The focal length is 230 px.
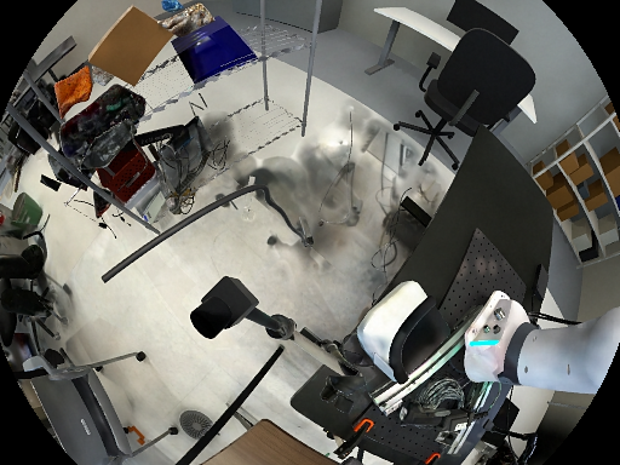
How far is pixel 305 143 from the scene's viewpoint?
1.493 metres

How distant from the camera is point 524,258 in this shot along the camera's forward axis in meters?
0.525

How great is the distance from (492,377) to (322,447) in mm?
1173

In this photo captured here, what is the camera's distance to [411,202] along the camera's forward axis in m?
1.347

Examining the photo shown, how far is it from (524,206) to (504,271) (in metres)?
0.366

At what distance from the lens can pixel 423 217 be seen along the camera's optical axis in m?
1.323

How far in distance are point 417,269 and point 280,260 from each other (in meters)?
0.857

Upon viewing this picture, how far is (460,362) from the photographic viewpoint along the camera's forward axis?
397 mm

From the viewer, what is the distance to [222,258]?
119.8cm

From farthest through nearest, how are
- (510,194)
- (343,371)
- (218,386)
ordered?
(218,386)
(510,194)
(343,371)

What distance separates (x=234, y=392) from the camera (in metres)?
0.968

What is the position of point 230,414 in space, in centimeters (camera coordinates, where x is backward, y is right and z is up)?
(-60.0, -28.8, -66.2)

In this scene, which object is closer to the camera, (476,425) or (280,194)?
(476,425)

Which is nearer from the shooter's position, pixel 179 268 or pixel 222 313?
pixel 222 313

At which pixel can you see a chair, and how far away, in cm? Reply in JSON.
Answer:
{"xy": [142, 355], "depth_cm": 92.7}

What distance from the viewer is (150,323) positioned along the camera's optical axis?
1.027 m

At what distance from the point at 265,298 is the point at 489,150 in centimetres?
127.0

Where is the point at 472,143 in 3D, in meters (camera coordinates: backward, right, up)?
(-0.659, 0.618, 0.338)
